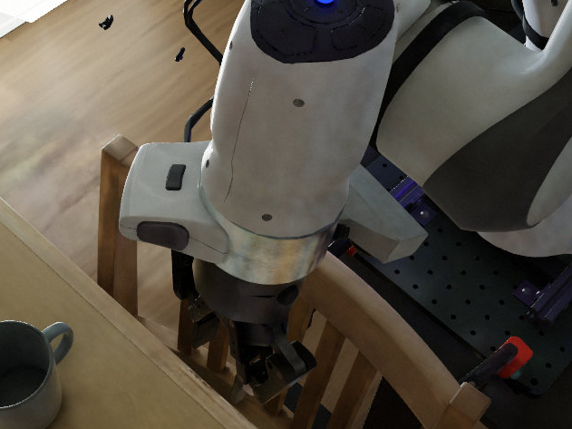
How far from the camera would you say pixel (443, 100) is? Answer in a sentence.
Relative to the camera, pixel (443, 100) sits at a depth of 45.1 cm.
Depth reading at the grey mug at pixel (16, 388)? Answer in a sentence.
The camera is separated from the grey mug at pixel (16, 388) by 84.1 cm.
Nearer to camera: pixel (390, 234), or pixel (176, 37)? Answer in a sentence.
When pixel (390, 234) and pixel (176, 37) are compared by distance to the camera, the closer is pixel (390, 234).
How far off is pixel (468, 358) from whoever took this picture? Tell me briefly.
Measured from the camera, pixel (468, 358) is 89.1 cm away.
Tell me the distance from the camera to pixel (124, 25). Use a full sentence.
The distance from the camera to pixel (124, 25) comes out to 221.4 cm.
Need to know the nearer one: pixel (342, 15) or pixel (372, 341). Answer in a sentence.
Comparing pixel (342, 15) with pixel (372, 341), the nearer to the camera is pixel (342, 15).
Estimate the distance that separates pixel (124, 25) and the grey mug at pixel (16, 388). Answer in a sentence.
In the real scene, pixel (124, 25) and the grey mug at pixel (16, 388) are separated by 153.2 cm, point to point.
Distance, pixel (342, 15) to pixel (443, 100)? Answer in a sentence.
Pixel (443, 100) lies at a distance from pixel (342, 15) of about 8.3 cm.
